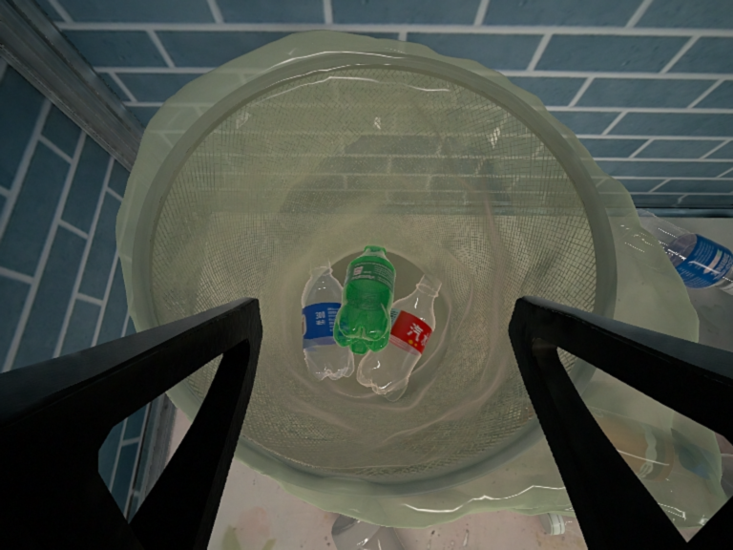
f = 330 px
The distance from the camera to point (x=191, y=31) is 281 millimetres.
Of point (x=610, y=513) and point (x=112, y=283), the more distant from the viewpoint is point (x=112, y=283).
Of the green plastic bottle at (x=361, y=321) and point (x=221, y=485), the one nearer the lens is point (x=221, y=485).
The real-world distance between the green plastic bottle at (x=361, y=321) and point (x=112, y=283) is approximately 296 millimetres.
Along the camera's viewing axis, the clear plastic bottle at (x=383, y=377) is 359 millimetres out.
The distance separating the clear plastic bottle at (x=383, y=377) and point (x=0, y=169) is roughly 383 millimetres.
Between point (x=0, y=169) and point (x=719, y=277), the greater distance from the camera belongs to point (x=719, y=277).
